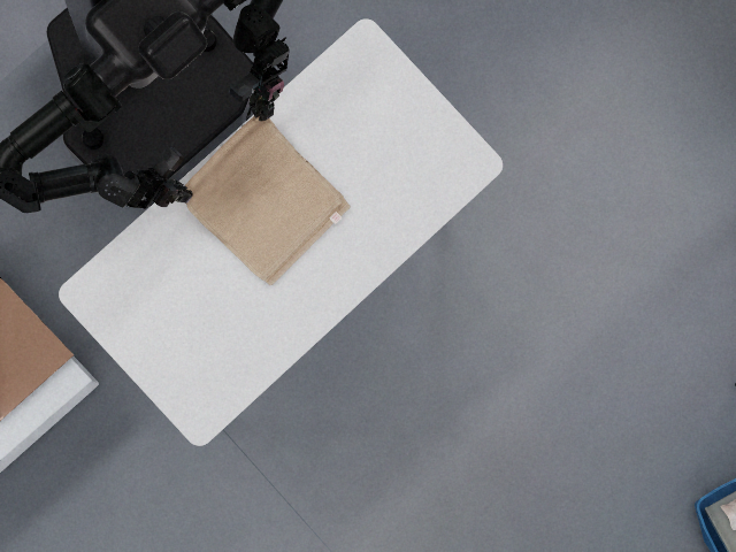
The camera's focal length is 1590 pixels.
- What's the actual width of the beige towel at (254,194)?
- The beige towel at (254,194) measures 0.38 m across.
